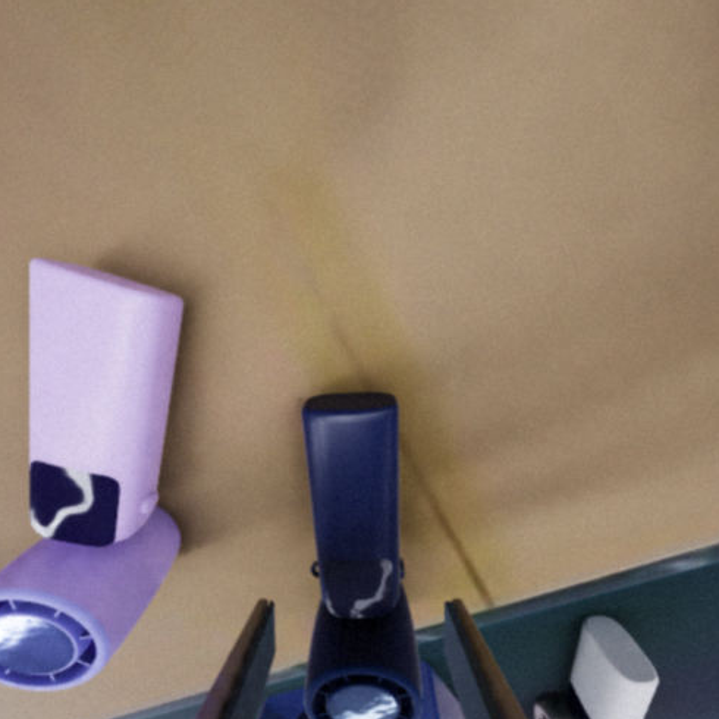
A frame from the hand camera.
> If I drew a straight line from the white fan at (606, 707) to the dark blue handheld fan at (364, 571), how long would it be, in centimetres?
21.4 cm.
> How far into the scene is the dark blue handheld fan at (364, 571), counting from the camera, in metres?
0.103 m.
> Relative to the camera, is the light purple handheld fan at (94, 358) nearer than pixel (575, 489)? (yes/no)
Yes.
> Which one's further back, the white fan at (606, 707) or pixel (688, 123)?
The white fan at (606, 707).
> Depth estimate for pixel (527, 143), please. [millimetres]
100 mm.
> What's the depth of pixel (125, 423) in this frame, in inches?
3.6 in.
